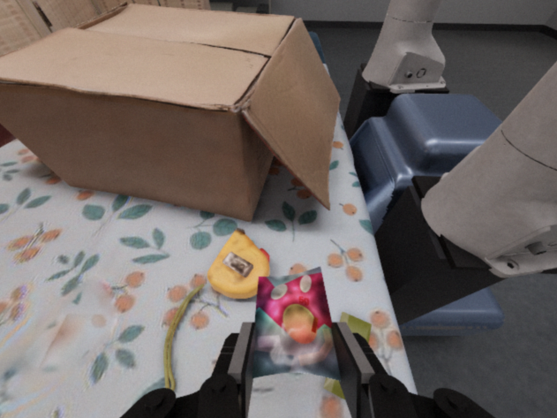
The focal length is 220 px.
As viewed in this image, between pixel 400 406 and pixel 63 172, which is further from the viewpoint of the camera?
pixel 63 172

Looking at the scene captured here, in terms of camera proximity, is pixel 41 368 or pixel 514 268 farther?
pixel 514 268

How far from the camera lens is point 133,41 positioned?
0.307 metres

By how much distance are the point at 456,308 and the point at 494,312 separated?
113 mm

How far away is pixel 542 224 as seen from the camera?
24.5 cm

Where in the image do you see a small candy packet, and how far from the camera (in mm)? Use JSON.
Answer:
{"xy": [288, 302], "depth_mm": 125}

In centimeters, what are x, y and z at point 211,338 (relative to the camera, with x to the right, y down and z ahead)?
(-7.4, 14.4, 24.9)

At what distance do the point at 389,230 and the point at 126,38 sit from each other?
54.3cm

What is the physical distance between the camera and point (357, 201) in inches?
14.55

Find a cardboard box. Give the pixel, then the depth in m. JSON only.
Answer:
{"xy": [165, 140], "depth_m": 0.249}

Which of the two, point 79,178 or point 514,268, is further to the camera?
point 79,178

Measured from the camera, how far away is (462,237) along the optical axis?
308 millimetres

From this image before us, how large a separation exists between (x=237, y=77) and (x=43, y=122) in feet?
0.780

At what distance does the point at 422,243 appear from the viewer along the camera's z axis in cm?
35.5

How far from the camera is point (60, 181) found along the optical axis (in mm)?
388

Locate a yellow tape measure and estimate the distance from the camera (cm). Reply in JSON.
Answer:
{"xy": [233, 262], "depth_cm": 26.5}

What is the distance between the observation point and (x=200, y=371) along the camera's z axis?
231 mm

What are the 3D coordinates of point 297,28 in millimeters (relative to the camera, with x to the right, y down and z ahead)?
(31, -293, 366)

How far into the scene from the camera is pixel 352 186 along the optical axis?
389 mm

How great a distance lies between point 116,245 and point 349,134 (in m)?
0.722
